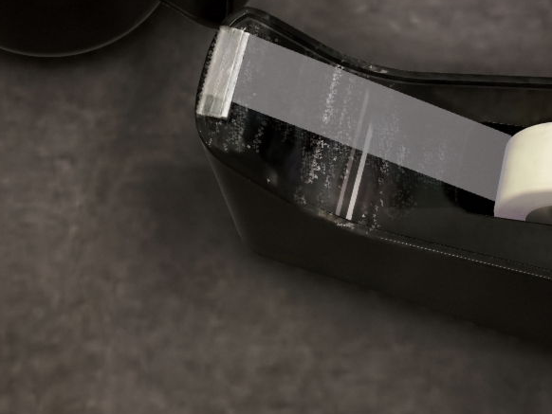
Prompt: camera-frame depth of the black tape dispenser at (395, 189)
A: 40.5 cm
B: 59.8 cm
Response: A

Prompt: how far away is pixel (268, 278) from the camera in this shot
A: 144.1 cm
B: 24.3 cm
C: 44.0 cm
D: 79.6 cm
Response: C

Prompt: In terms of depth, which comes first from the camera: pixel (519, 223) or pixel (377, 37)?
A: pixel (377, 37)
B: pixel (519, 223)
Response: B

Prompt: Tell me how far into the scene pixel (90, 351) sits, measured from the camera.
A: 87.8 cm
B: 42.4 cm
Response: B

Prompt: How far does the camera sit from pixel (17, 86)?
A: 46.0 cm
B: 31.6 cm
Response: A

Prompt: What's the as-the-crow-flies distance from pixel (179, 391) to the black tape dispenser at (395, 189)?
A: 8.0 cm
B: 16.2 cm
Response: A

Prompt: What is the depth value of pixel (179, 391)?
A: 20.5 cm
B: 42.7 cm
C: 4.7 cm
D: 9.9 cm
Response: B

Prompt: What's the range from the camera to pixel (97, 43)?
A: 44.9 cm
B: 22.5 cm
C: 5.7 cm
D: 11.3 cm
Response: A

